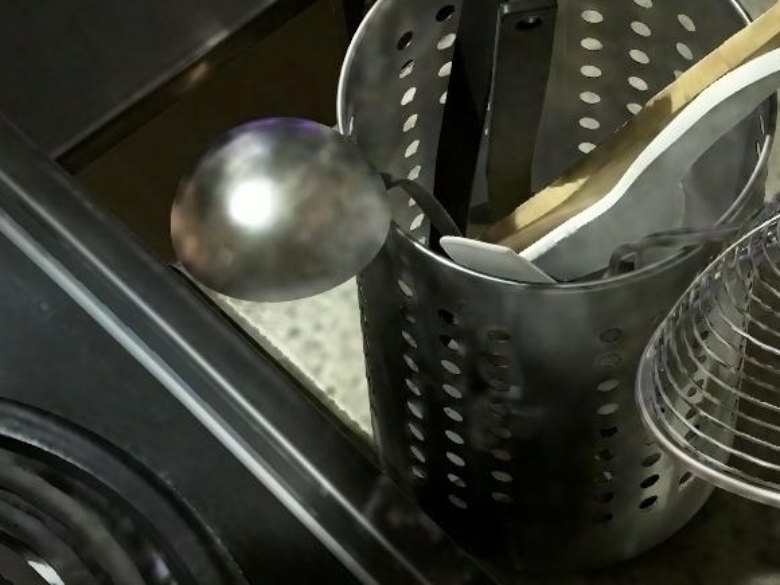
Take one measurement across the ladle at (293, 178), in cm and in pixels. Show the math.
Real size ≈ 4.9 cm
Opposite edges: (269, 118), (336, 287)
Apparent size = √((336 − 269)² + (287 − 118)²) = 182 px
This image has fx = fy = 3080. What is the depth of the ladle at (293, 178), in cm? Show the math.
Depth = focal length × real size ÷ apparent size = 3080 × 4.9 ÷ 182 = 82.9 cm
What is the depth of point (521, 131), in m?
0.864
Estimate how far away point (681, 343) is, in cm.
84.6
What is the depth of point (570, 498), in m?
0.907
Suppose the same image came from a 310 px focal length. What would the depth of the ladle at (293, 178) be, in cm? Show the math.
Depth = focal length × real size ÷ apparent size = 310 × 4.9 ÷ 182 = 8.3 cm
